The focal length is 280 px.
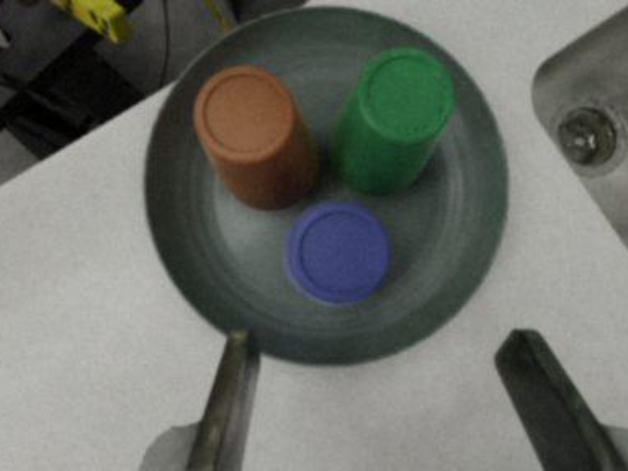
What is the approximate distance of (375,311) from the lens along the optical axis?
21.1 cm

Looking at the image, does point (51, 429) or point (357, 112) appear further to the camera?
point (51, 429)

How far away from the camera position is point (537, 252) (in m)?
0.221

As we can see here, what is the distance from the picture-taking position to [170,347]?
22.3 centimetres

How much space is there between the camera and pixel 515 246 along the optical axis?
8.72 inches

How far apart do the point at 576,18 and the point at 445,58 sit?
0.498ft

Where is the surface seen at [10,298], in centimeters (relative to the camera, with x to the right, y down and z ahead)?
(-23.0, 4.8, 22.8)

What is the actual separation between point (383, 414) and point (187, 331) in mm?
166

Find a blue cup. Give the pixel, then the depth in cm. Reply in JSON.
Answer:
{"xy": [354, 252], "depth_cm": 14.0}

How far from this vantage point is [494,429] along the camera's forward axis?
0.702ft

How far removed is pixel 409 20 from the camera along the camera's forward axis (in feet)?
0.768

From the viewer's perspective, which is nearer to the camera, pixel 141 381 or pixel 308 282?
pixel 308 282

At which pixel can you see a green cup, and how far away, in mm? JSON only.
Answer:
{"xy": [408, 123], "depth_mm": 143}

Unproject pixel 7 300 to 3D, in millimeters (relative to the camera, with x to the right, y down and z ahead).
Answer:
(-233, 49, 228)

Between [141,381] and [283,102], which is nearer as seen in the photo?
[283,102]

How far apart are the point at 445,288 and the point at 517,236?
8.3 cm

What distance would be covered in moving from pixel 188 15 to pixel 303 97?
1297 millimetres

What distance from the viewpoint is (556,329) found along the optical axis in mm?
217

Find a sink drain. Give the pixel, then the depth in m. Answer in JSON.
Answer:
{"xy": [586, 138], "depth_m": 0.401}

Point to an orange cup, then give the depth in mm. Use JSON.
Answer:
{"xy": [260, 115], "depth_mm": 145}

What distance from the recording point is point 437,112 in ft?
0.468
